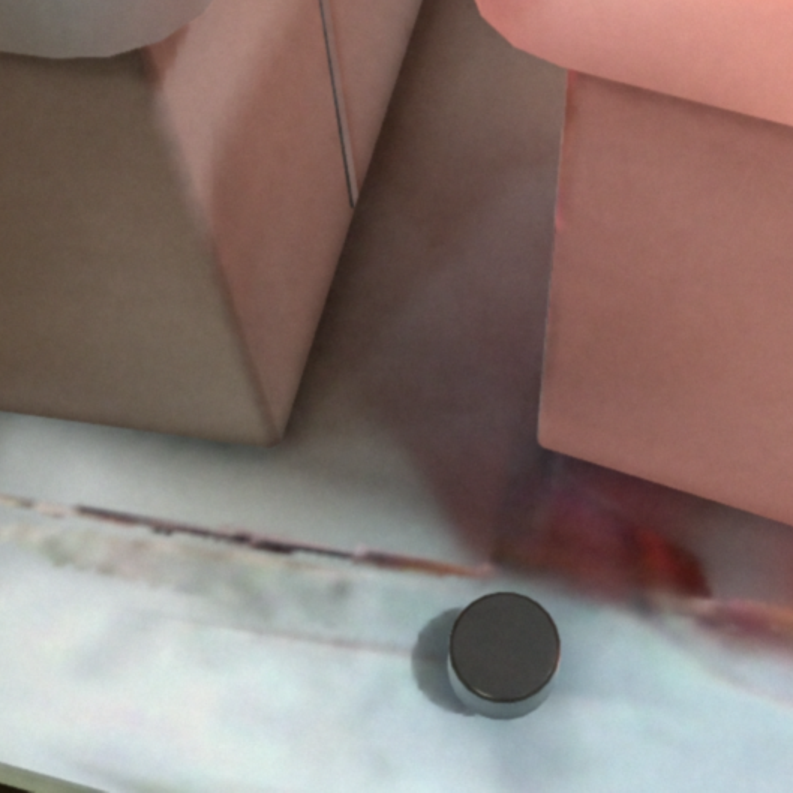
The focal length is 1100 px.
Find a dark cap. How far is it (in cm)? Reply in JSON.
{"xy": [504, 649], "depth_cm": 16.3}
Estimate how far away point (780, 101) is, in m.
0.092
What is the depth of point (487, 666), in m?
0.162
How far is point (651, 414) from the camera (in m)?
0.168
